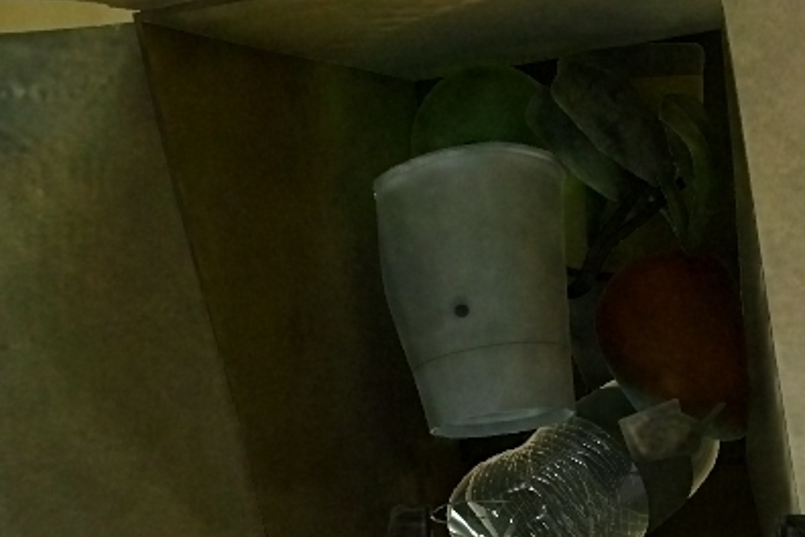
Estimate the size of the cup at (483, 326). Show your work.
Real size ≈ 12.6 cm
Endpoints: (466, 144), (494, 435)
Apparent size = √((494 - 466)² + (435 - 144)²) = 292 px
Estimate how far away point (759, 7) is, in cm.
17.5
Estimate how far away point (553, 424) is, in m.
0.336
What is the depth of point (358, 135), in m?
0.358
